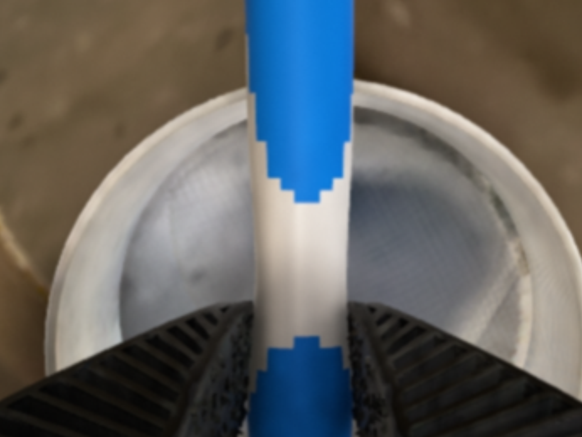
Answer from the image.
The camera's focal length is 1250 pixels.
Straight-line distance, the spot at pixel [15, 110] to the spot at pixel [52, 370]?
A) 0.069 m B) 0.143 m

A

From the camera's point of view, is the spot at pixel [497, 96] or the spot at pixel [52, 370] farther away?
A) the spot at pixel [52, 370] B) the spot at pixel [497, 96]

B

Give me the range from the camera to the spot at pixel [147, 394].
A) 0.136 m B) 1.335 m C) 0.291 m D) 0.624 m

A

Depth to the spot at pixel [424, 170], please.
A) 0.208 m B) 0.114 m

A

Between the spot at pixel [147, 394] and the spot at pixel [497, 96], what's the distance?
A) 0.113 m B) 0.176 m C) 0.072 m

A

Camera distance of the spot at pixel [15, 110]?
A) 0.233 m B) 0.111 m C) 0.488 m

A

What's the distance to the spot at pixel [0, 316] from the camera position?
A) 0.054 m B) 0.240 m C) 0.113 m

B

